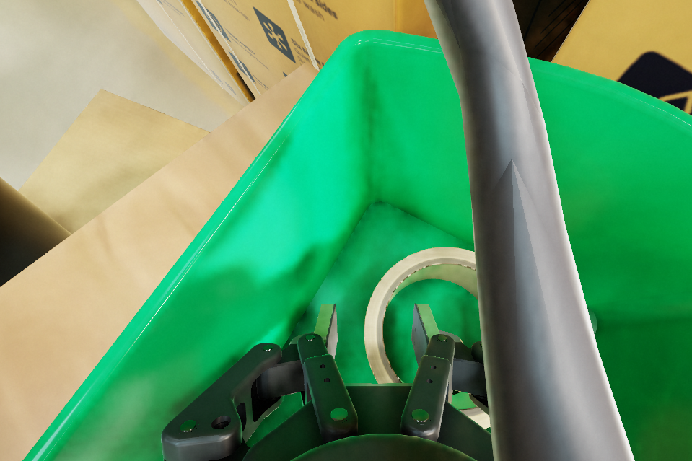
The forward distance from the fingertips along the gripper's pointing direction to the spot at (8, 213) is 15.9 centimetres.
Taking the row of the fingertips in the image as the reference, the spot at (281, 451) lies below it.
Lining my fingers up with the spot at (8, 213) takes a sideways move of 37.8 centimetres left.
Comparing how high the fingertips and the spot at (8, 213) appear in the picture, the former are lower.
